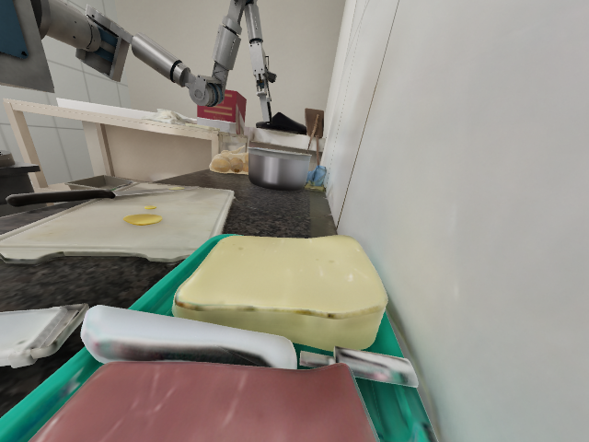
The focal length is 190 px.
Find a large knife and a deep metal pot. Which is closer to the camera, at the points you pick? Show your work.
Large knife: pixel (44, 197), depth ~ 33.6 cm
Deep metal pot: pixel (282, 169), depth ~ 67.0 cm
Comparison: 33.6 < 67.0
Answer: large knife
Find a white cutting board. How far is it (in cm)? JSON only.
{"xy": [76, 227], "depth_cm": 28.9}
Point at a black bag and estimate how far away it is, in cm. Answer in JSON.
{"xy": [282, 122], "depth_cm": 135.3}
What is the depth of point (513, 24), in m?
0.10
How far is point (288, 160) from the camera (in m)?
0.66
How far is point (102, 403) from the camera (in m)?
0.07
